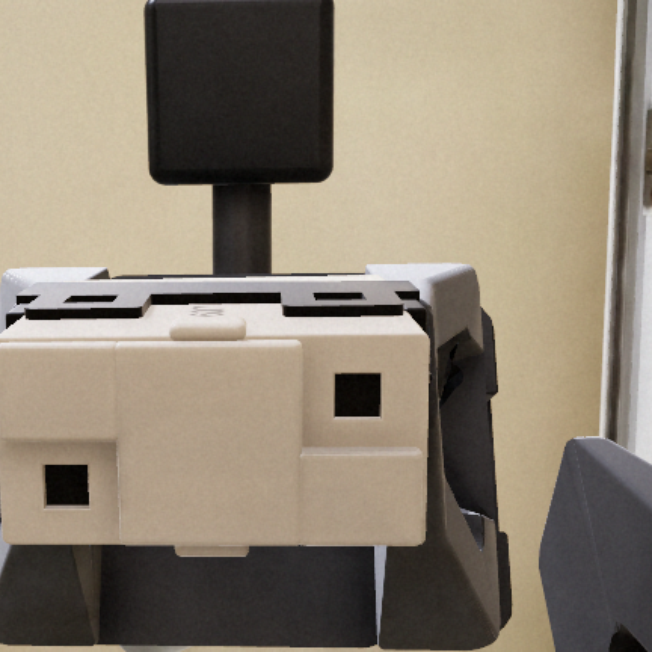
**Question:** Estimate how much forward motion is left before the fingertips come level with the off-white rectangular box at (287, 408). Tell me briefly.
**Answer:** Still 10 mm.

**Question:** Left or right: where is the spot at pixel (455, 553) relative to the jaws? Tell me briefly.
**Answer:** Right, as far as I can tell.

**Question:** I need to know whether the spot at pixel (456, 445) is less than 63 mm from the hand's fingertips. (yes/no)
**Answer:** no

